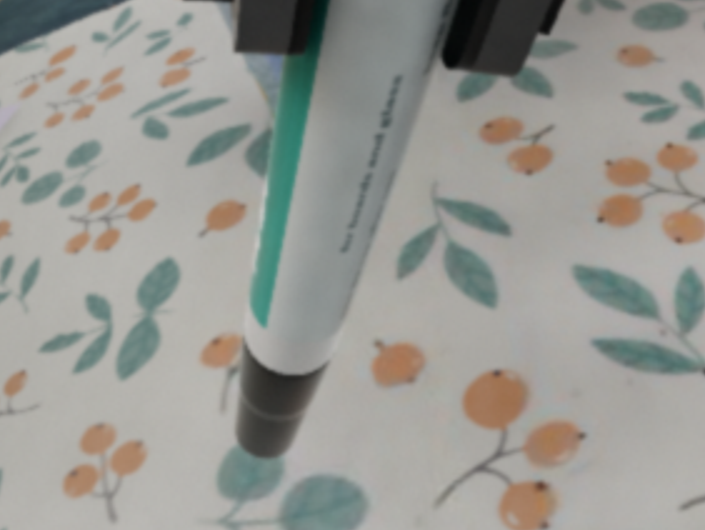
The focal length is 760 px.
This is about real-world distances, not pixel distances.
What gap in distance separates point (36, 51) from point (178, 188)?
0.360m

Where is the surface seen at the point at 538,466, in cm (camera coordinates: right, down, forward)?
(7.3, 7.6, 28.2)

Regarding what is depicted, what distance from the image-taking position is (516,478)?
0.281 metres

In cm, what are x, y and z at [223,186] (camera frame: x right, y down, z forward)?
(-7.7, -4.8, 45.3)

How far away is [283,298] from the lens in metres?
0.107

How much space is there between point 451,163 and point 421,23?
13.47 inches

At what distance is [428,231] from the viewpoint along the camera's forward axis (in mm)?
379

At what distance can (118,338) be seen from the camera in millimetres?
395

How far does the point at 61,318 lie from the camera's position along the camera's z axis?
0.420 meters

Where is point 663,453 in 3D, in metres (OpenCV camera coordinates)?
(0.121, 0.069, 0.269)

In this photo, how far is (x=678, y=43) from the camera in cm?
41.7

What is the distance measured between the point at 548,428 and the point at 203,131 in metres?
0.314

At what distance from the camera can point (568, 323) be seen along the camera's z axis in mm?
320

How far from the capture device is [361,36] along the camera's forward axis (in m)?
0.069

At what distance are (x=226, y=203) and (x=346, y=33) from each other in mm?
379

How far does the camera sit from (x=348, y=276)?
10.3cm
